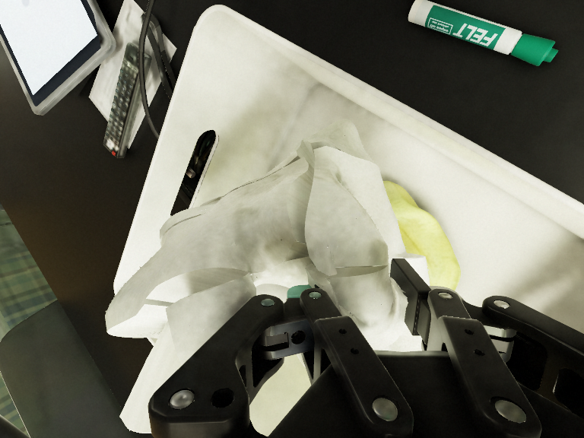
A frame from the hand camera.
How far do I need to slide sideways to line up with the green marker at [464, 23]?
A) right 10.6 cm
B) left 10.6 cm
Answer: A
Along the approach direction, how far is the green marker at [464, 23] past the fingertips?
A) 14.2 cm
B) 26.1 cm
Answer: A
As the gripper's camera sees it, which way, up or down, to aim at the green marker at [464, 23]?
A) down
B) up
Answer: B
